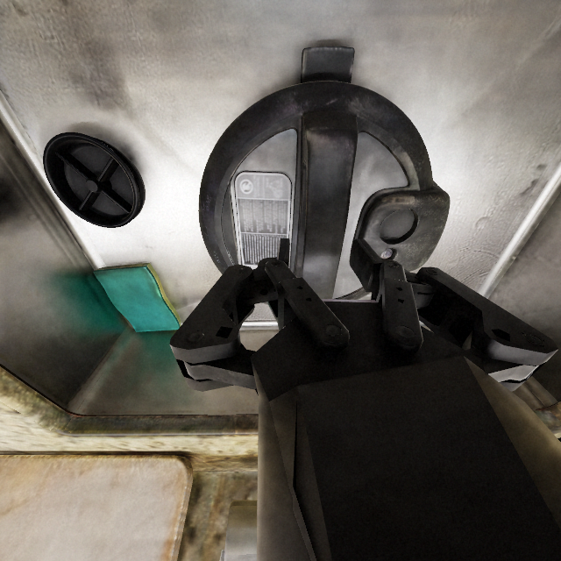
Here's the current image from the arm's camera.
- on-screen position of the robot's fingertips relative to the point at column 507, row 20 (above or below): below
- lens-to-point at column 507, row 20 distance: 15.9 centimeters
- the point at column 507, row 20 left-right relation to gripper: right
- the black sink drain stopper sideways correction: 22.9 centimeters left
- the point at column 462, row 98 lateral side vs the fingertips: right
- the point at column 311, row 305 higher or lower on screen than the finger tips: lower
